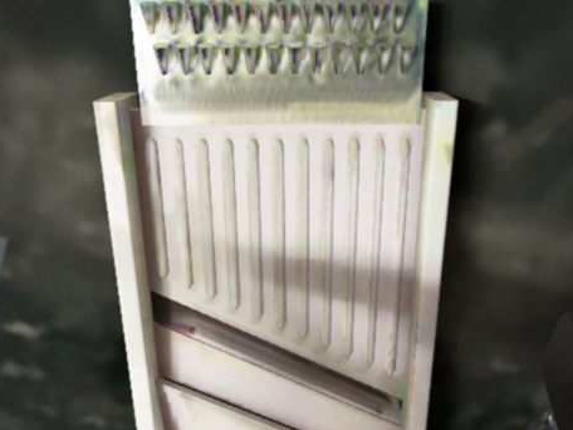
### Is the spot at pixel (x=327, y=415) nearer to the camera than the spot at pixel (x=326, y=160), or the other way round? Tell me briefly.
Should be the spot at pixel (x=326, y=160).

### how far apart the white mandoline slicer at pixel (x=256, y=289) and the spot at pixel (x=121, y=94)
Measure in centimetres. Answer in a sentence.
My estimate is 6.2 centimetres.

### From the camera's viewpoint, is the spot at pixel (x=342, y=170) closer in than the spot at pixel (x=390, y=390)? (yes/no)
yes

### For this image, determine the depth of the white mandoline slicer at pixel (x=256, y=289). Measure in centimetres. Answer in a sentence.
The white mandoline slicer at pixel (x=256, y=289) sits about 14.1 centimetres away.

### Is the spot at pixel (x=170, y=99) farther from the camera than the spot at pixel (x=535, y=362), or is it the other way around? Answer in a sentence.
My answer is the spot at pixel (x=535, y=362).

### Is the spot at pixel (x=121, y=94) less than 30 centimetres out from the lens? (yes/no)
yes

